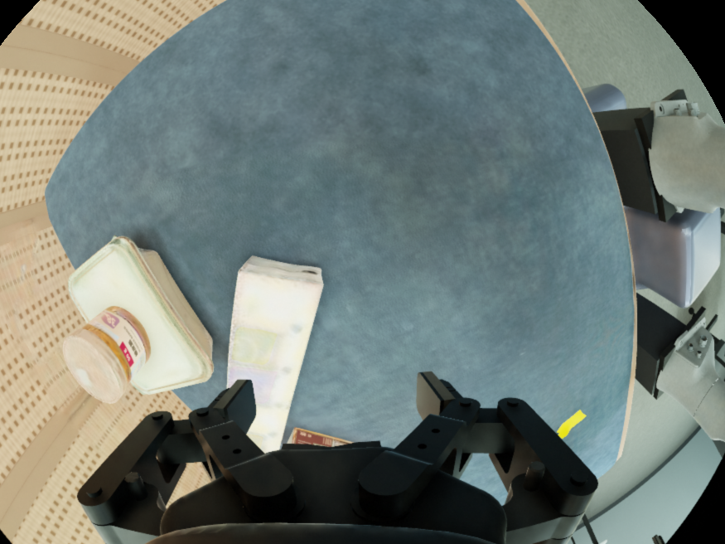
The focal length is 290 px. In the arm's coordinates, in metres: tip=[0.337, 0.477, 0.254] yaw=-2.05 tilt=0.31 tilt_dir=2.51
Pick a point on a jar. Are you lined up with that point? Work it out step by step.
Jar: pixel (135, 352)
Going straight down, the gripper lands at: (342, 276)
Error right in the image ≈ -0.232 m
Error up in the image ≈ -0.048 m
Image right, in the arm's axes = (cos(yaw), sin(yaw)) = (cos(-2.05), sin(-2.05)) = (-0.461, -0.887)
Image up, in the arm's axes = (-sin(yaw), cos(yaw)) = (0.887, -0.461)
Move = error right × image right + error up × image up = -0.232 × (-0.461, -0.887) + (-0.048) × (0.887, -0.461) = (0.064, 0.228) m
Goal = tip + move = (0.337, 0.477) + (0.064, 0.228) = (0.401, 0.705) m
Distance to move = √(0.064² + 0.228²) = 0.237 m
Lined up (within 0.02 m)? 0.237 ≥ 0.02, so no
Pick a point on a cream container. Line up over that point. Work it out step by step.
Cream container: pixel (192, 324)
Going straight down, the gripper lands at: (342, 276)
Error right in the image ≈ -0.182 m
Error up in the image ≈ -0.045 m
Image right, in the arm's axes = (cos(yaw), sin(yaw)) = (cos(-2.05), sin(-2.05)) = (-0.461, -0.887)
Image up, in the arm's axes = (-sin(yaw), cos(yaw)) = (0.887, -0.461)
Move = error right × image right + error up × image up = -0.182 × (-0.461, -0.887) + (-0.045) × (0.887, -0.461) = (0.044, 0.182) m
Goal = tip + move = (0.337, 0.477) + (0.044, 0.182) = (0.381, 0.659) m
Distance to move = √(0.044² + 0.182²) = 0.187 m
Already lined up (within 0.02 m)? 0.187 ≥ 0.02, so no
